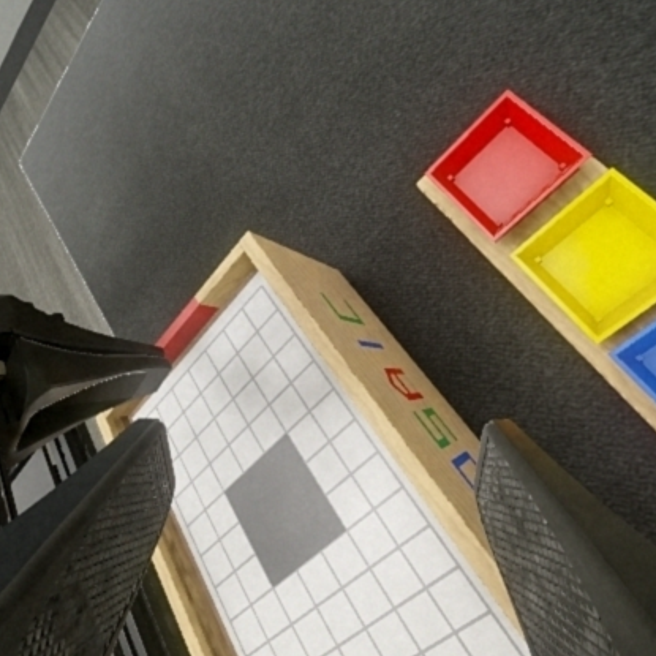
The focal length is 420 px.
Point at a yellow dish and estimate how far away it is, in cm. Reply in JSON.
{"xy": [626, 229], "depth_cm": 20.4}
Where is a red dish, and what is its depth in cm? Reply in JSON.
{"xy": [489, 179], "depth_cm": 23.9}
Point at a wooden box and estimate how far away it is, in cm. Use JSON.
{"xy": [441, 470], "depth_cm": 16.8}
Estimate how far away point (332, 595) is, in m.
0.184
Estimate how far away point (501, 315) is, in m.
0.239
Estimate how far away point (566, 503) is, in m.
0.066
